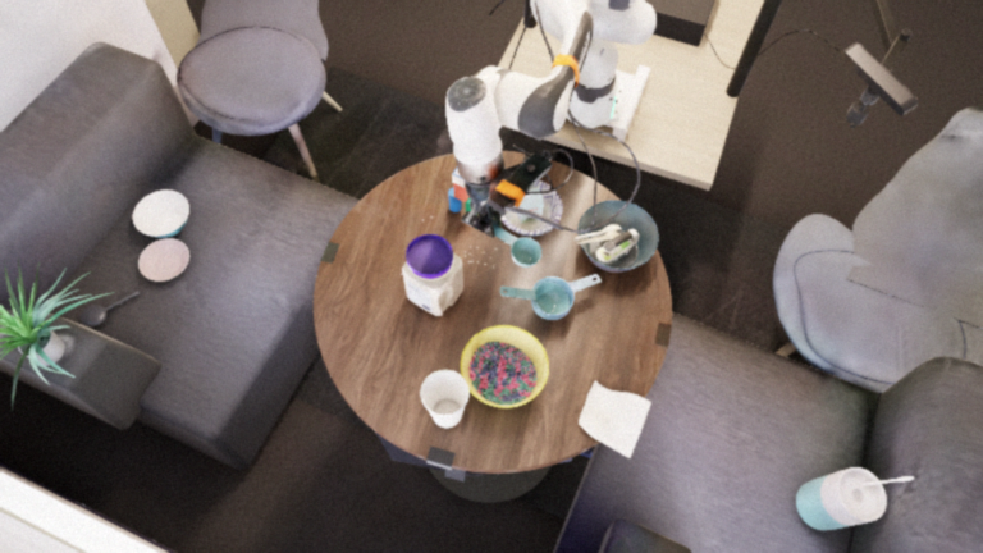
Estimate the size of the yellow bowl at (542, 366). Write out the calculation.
True span ≈ 17.5 cm
Opposite edges: (460, 366), (549, 366)
Apparent span = 549 − 460 = 89 px
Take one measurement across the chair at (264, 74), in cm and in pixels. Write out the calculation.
True span ≈ 56.1 cm
Opposite edges: (188, 52), (328, 94)
Apparent span = √((328 − 188)² + (94 − 52)²) = 146 px
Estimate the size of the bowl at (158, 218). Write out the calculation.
True span ≈ 15.3 cm
Opposite edges: (161, 191), (161, 237)
Apparent span = 237 − 191 = 46 px
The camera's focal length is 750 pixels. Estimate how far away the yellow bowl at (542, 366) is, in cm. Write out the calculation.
Depth = focal length × true span ÷ apparent span = 750 × 17.5 ÷ 89 = 147.5 cm
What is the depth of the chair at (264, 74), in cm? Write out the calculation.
Depth = focal length × true span ÷ apparent span = 750 × 56.1 ÷ 146 = 288.2 cm
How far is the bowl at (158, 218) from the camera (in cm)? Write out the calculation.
Depth = focal length × true span ÷ apparent span = 750 × 15.3 ÷ 46 = 249.5 cm
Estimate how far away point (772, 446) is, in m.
2.138
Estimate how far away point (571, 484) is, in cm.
249.0
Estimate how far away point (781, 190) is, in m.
3.091
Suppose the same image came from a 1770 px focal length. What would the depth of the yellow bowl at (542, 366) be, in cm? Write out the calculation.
Depth = focal length × true span ÷ apparent span = 1770 × 17.5 ÷ 89 = 348.0 cm
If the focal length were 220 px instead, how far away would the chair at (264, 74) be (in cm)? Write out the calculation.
Depth = focal length × true span ÷ apparent span = 220 × 56.1 ÷ 146 = 84.5 cm
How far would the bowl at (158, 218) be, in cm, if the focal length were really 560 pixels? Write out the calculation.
Depth = focal length × true span ÷ apparent span = 560 × 15.3 ÷ 46 = 186.3 cm
